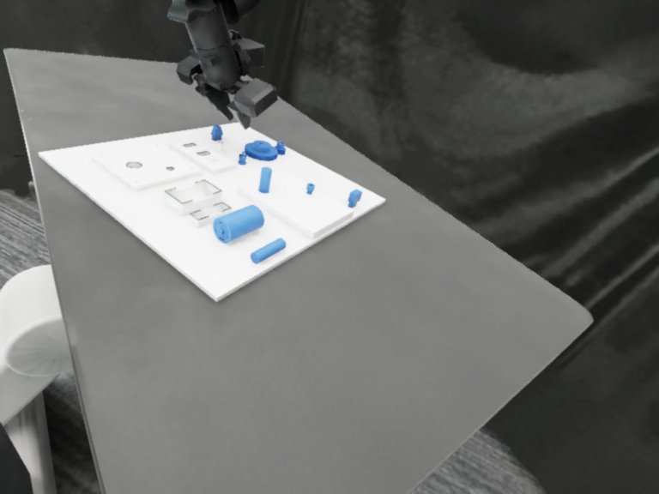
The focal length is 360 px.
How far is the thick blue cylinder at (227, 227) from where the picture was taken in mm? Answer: ~436 millimetres
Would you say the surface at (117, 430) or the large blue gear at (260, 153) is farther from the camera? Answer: the large blue gear at (260, 153)
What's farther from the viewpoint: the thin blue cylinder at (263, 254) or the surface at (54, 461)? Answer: the surface at (54, 461)
